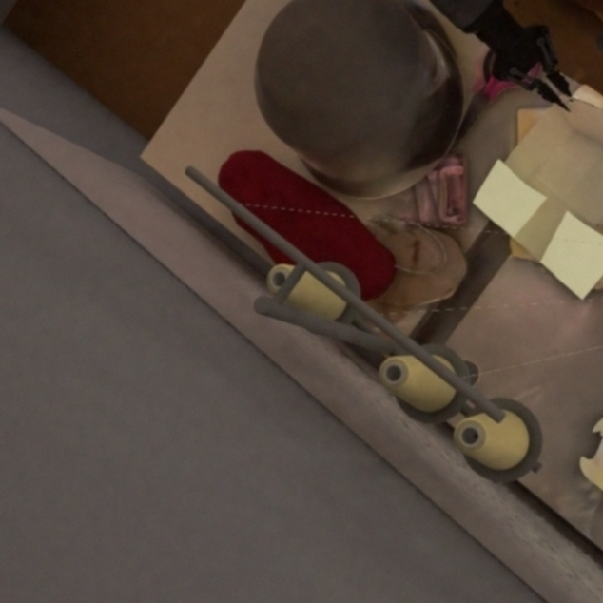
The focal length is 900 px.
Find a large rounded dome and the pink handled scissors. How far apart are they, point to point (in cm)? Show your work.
Large rounded dome: pixel (326, 49), depth ≈ 124.0 cm
Pink handled scissors: pixel (478, 107), depth ≈ 141.6 cm
Difference in the image plane ≈ 24.0 cm
Depth difference = 141.6 - 124.0 = 17.6 cm
Distance = √(difference in the image plane² + depth difference²) = √(24.0² + 17.6²) = 29.8 cm
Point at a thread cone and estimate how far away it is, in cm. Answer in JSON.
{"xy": [490, 448], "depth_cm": 87.1}
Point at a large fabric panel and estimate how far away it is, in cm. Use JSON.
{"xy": [571, 154], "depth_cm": 130.2}
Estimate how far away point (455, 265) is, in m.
1.367
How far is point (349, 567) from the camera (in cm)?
66.4
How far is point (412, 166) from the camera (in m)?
1.393
